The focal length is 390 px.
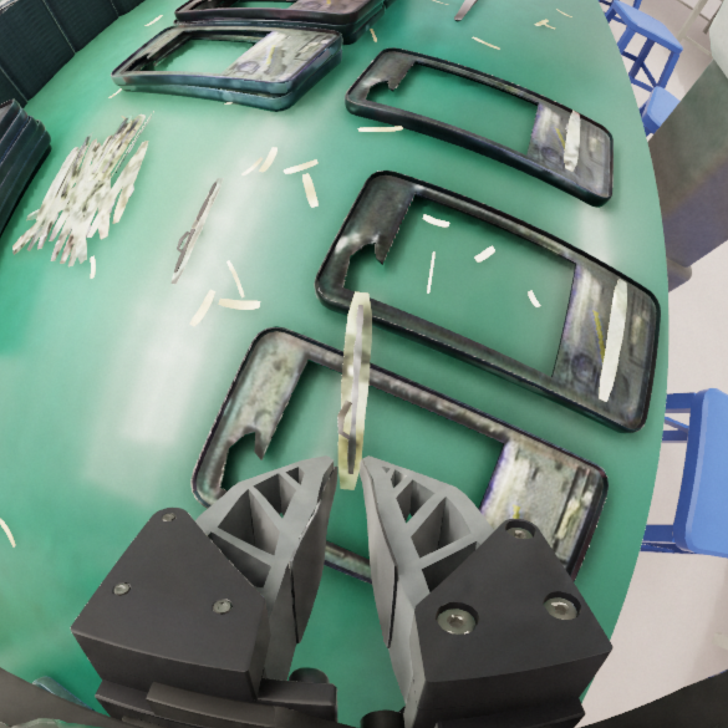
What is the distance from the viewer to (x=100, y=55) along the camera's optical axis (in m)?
0.246

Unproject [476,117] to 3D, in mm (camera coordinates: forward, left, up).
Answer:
(207, -70, 156)

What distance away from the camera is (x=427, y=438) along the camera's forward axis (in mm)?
157

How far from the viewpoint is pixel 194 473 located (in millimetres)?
142

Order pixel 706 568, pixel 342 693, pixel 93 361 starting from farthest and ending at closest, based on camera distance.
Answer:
pixel 706 568
pixel 93 361
pixel 342 693

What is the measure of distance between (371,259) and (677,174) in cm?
31.3

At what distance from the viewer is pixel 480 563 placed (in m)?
0.051

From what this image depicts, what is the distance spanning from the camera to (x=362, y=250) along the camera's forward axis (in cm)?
17.9

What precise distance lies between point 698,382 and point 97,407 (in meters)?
1.454

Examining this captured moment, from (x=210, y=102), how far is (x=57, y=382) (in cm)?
19.9

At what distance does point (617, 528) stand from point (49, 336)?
30.9cm

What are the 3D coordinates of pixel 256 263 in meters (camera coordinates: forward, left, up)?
(0.177, 0.050, 0.048)

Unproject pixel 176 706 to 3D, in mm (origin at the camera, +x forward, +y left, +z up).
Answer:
(29, 22, -39)

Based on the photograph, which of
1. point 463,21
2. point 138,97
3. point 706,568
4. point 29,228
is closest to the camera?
point 29,228

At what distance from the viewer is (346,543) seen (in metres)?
0.146

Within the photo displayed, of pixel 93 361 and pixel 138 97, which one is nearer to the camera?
pixel 93 361

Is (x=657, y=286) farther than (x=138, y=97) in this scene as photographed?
No

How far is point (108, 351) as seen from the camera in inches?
6.50

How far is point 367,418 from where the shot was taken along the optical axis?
0.521 feet

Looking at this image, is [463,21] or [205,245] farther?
[463,21]

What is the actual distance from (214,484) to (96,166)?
0.212 m

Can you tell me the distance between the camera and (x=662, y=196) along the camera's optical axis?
27.2 centimetres

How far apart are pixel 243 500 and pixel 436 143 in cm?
20.8
